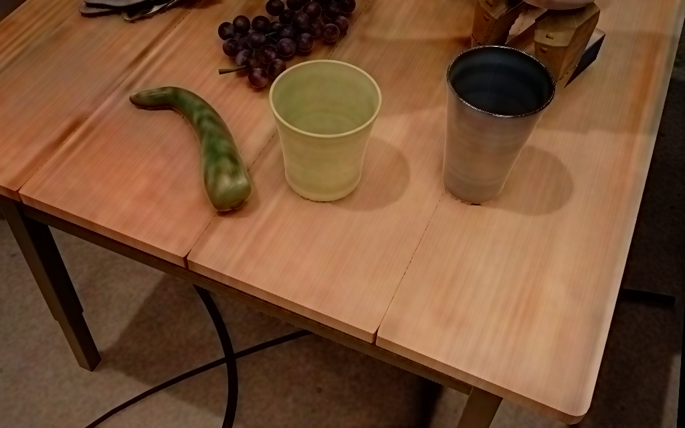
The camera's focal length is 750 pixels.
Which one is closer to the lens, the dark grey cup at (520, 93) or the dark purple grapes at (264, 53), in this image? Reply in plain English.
Depth-wise, of the dark grey cup at (520, 93) and the dark purple grapes at (264, 53), the nearer is the dark grey cup.

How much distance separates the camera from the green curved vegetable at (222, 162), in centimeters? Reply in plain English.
The camera depth at the green curved vegetable at (222, 162) is 55.6 centimeters.

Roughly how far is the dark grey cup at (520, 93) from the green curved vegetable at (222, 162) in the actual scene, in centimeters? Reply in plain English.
The dark grey cup at (520, 93) and the green curved vegetable at (222, 162) are 22.5 centimeters apart.

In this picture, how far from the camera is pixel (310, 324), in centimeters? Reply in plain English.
Pixel (310, 324) lies at roughly 64.6 centimeters from the camera.

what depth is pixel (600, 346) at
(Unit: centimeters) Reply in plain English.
The camera is separated from pixel (600, 346) by 51.2 centimeters.

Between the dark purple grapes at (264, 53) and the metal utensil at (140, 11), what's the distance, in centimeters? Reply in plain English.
The straight-line distance between the dark purple grapes at (264, 53) and the metal utensil at (140, 11) is 14.7 centimeters.

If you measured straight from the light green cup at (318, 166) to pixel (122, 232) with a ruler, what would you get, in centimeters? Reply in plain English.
Straight-line distance, the light green cup at (318, 166) to pixel (122, 232): 15.2 centimeters.

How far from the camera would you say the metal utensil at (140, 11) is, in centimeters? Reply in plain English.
The metal utensil at (140, 11) is at a depth of 71.5 centimeters.

